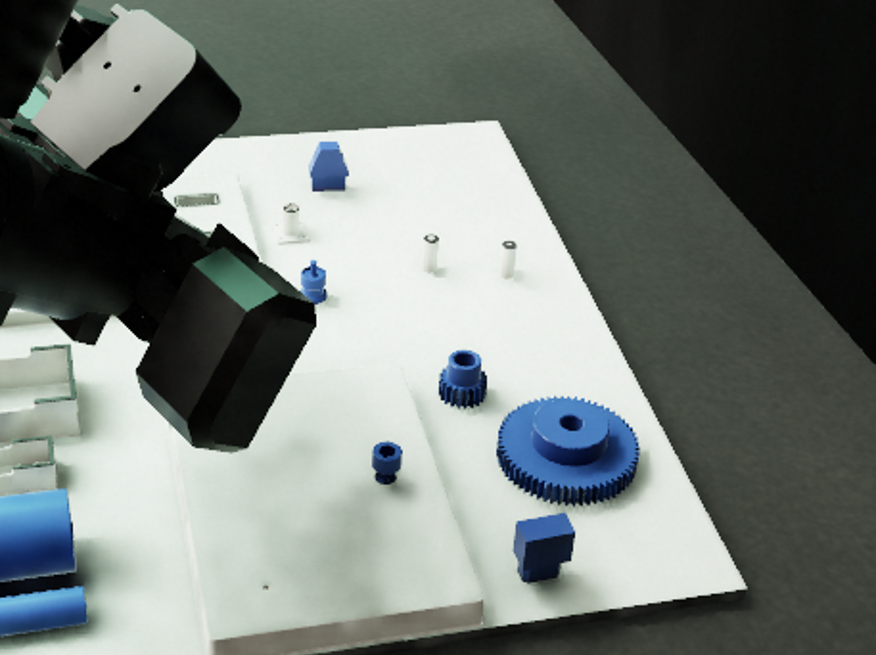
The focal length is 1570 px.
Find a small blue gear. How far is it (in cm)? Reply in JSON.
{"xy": [470, 378], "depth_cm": 70.9}
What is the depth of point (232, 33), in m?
1.00
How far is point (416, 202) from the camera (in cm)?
85.0
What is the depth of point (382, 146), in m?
0.89
